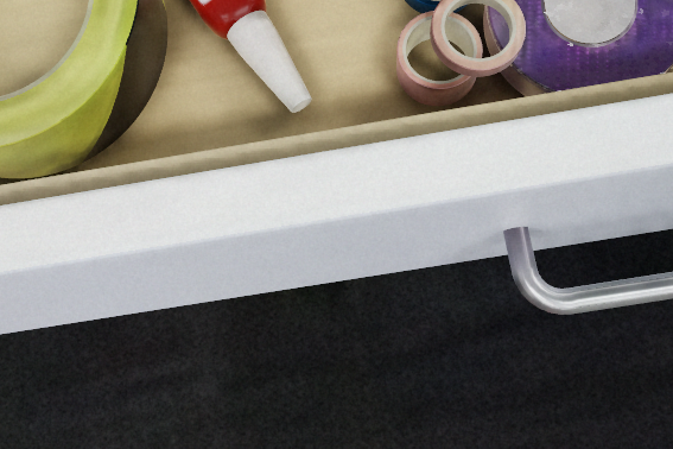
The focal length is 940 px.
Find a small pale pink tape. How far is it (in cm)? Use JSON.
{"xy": [495, 63], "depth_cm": 33.2}
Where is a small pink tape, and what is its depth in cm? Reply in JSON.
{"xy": [412, 32], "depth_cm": 34.9}
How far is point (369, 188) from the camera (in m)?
0.247
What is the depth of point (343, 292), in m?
1.055
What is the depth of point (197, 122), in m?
0.369
